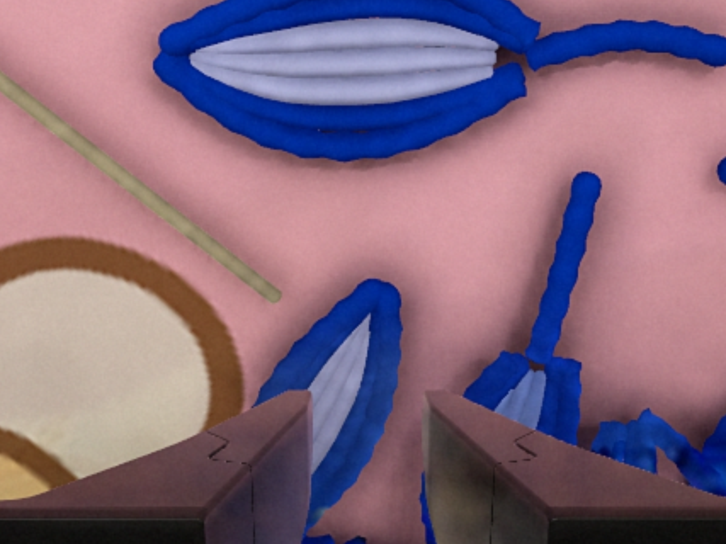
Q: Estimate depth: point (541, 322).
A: 219 millimeters
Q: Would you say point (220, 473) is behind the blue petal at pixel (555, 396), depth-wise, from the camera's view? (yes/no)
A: no
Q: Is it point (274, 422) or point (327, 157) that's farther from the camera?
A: point (327, 157)
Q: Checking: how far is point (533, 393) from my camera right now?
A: 224 millimeters
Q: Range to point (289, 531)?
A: 149 millimeters
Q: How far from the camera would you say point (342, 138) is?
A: 205 millimeters
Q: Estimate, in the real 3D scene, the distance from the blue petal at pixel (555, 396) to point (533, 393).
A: 5 millimeters
